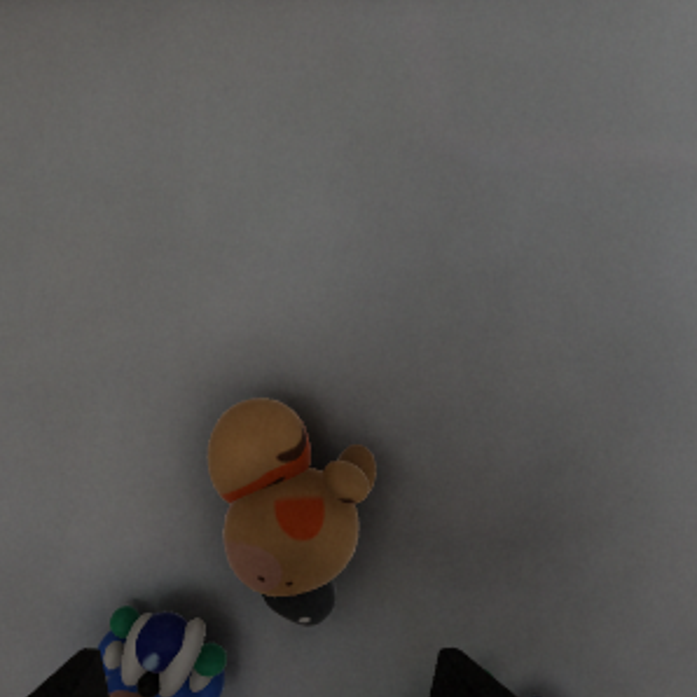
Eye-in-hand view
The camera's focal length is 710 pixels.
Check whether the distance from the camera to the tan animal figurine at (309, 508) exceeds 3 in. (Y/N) Y
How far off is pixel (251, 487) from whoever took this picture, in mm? 159 mm from the camera.
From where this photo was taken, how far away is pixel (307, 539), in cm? Pixel (307, 539) sits about 15.2 cm away.
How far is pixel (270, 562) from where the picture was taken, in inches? Pixel (270, 562) sits about 6.0 in away.
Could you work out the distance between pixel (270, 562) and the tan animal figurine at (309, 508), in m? Roughly 0.015 m in a straight line.
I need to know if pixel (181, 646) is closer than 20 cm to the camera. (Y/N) Y
